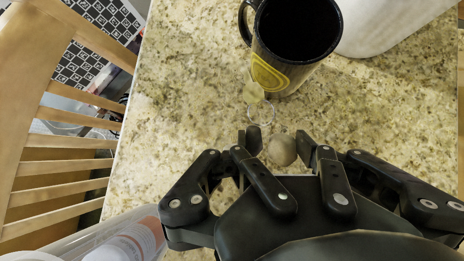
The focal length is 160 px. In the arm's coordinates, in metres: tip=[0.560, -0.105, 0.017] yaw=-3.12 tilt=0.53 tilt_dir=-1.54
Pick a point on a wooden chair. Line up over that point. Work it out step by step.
Wooden chair: at (26, 30)
Spot straight below the gripper: (260, 140)
Error right in the image ≈ -0.314 m
Error up in the image ≈ 0.145 m
Image right, in the arm's axes = (cos(yaw), sin(yaw)) = (cos(-3.12), sin(-3.12)) = (-1.000, -0.022)
Image up, in the arm's axes = (-sin(yaw), cos(yaw)) = (0.022, -1.000)
Move = error right × image right + error up × image up = -0.314 × (-1.000, -0.022) + 0.145 × (0.022, -1.000) = (0.317, -0.138) m
Target = tip + move = (0.560, -0.105) + (0.317, -0.138) = (0.877, -0.243) m
Length of the move = √(0.317² + (-0.138)²) = 0.346 m
Already lined up (within 0.02 m)? 0.346 ≥ 0.02, so no
